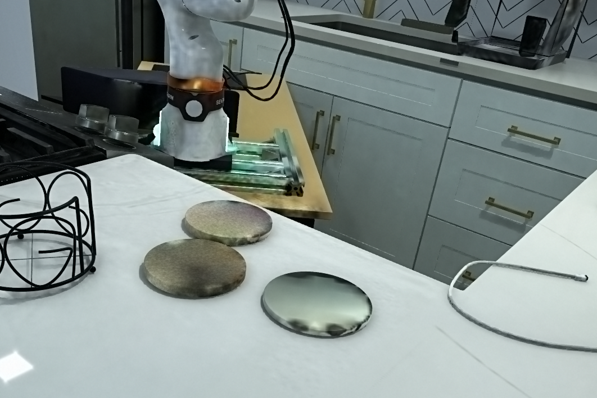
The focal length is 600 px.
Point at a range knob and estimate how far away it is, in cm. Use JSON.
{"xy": [122, 127], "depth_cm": 88.6}
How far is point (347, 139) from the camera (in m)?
2.211
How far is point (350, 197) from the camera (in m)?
2.287
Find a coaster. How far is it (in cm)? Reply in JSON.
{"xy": [211, 277], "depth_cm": 56.0}
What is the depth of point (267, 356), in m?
0.484
